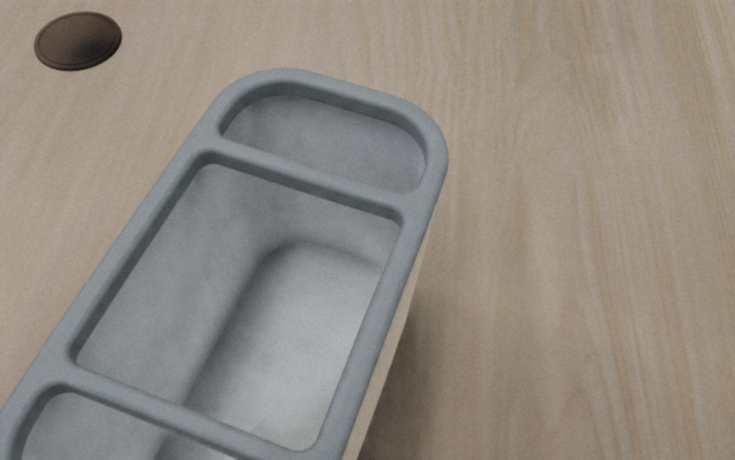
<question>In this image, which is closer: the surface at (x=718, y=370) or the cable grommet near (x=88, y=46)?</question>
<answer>The surface at (x=718, y=370) is in front.</answer>
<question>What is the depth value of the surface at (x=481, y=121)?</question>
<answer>Approximately 35.3 centimeters.</answer>
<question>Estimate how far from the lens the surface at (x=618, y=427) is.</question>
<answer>The depth is 26.6 centimeters.</answer>
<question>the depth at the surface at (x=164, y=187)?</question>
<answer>Looks like 18.6 centimeters.</answer>
